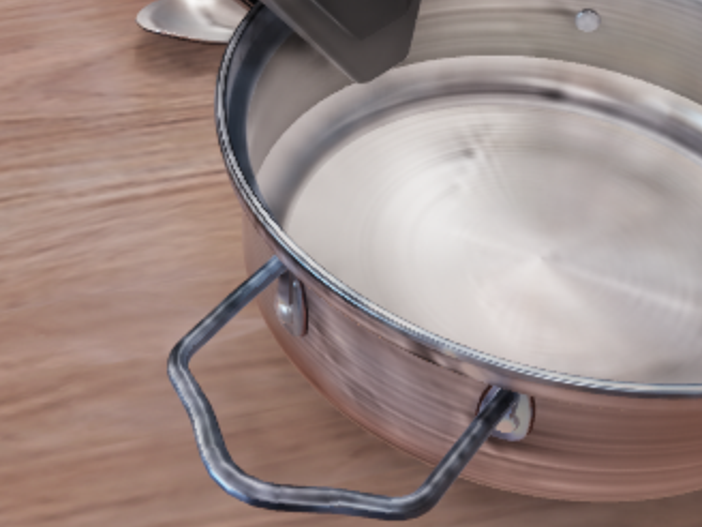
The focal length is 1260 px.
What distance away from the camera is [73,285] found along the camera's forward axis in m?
0.224

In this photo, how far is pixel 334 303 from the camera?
5.73 inches

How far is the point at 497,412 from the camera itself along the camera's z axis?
138 millimetres

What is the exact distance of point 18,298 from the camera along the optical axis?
0.221m

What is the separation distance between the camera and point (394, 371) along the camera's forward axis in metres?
0.151

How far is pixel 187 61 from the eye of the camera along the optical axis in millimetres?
288

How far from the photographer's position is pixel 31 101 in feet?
0.899
